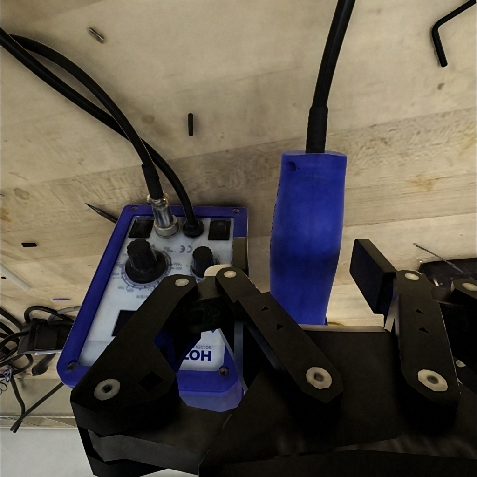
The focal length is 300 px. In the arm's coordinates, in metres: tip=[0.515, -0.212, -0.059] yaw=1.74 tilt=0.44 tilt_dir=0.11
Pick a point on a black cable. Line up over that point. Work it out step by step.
Black cable: pixel (15, 51)
Spot straight below the gripper: (293, 211)
Gap right in the image ≈ -0.146 m
Gap up in the image ≈ 0.080 m
Image right, in the arm's axes = (cos(yaw), sin(yaw)) = (cos(1.74), sin(1.74)) = (-0.168, 0.986)
Image up, in the arm's axes = (-sin(yaw), cos(yaw)) = (-0.986, -0.168)
Move = gap right × image right + gap up × image up = -0.146 × (-0.168, 0.986) + 0.080 × (-0.986, -0.168) = (-0.054, -0.157) m
New position = tip + move = (0.515, -0.212) + (-0.054, -0.157) = (0.461, -0.369) m
Distance to move = √((-0.054)² + (-0.157)²) = 0.166 m
Lined up to begin with (within 0.02 m)? 0.166 ≥ 0.02, so no
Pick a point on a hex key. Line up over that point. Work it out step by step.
Hex key: pixel (435, 28)
Spot straight below the gripper: (293, 211)
Gap right in the image ≈ 0.060 m
Gap up in the image ≈ 0.088 m
Image right, in the arm's axes = (cos(yaw), sin(yaw)) = (cos(1.74), sin(1.74)) = (-0.168, 0.986)
Image up, in the arm's axes = (-sin(yaw), cos(yaw)) = (-0.986, -0.168)
Move = gap right × image right + gap up × image up = 0.060 × (-0.168, 0.986) + 0.088 × (-0.986, -0.168) = (-0.097, 0.044) m
New position = tip + move = (0.515, -0.212) + (-0.097, 0.044) = (0.418, -0.168) m
Distance to move = √((-0.097)² + 0.044²) = 0.107 m
Lined up to begin with (within 0.02 m)? 0.107 ≥ 0.02, so no
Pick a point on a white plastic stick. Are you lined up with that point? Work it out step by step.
White plastic stick: pixel (12, 275)
Spot straight below the gripper: (293, 211)
Gap right in the image ≈ -0.288 m
Gap up in the image ≈ -0.149 m
Image right, in the arm's axes = (cos(yaw), sin(yaw)) = (cos(1.74), sin(1.74)) = (-0.168, 0.986)
Image up, in the arm's axes = (-sin(yaw), cos(yaw)) = (-0.986, -0.168)
Move = gap right × image right + gap up × image up = -0.288 × (-0.168, 0.986) + (-0.149) × (-0.986, -0.168) = (0.195, -0.259) m
New position = tip + move = (0.515, -0.212) + (0.195, -0.259) = (0.710, -0.471) m
Distance to move = √(0.195² + (-0.259)²) = 0.324 m
Lined up (within 0.02 m)? 0.324 ≥ 0.02, so no
